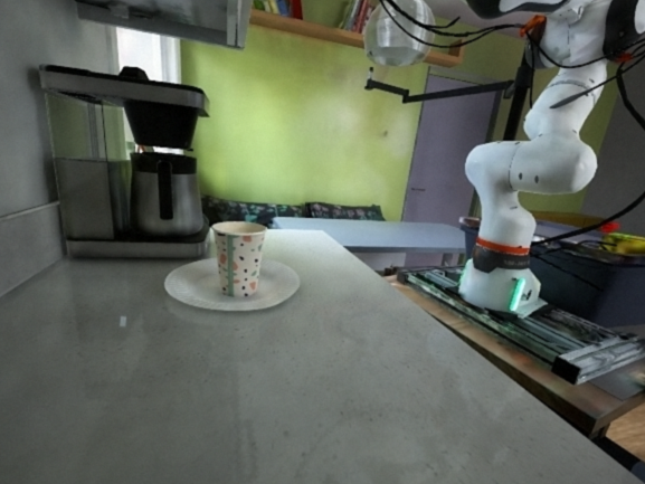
What's the depth to the coffee filter basket near (x=166, y=123)? 59.1 cm
Depth to the white plate near (x=186, y=287), please. 49.3 cm
The speckled paper cup near (x=234, y=253) is how far from the camera? 46.1 cm
depth of the steel coffee carafe near (x=155, y=195) 62.2 cm
